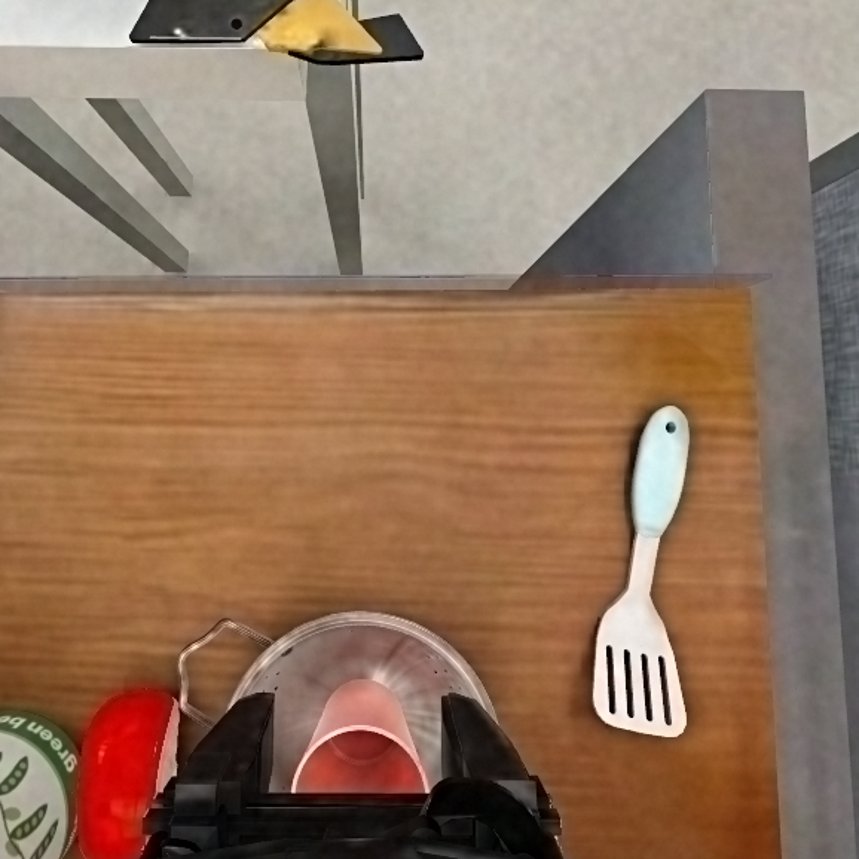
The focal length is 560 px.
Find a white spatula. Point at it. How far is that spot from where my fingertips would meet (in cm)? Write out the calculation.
Where the fingertips would meet: at (357, 727), depth ≈ 18.0 cm
White spatula: at (647, 627), depth ≈ 22.6 cm
Forward = object depth - fingertip depth = 22.6 - 18.0 = 4.6 cm
Right of the fingertips ≈ 11.7 cm
Down from the fingertips ≈ -1.1 cm
Straight-line distance = √(forward² + right² + down²) = √(4.6² + 11.7² + (-1.1)²) = 12.6 cm
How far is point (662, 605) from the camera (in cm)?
23.0
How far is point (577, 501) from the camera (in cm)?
23.5
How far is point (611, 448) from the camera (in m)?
0.24
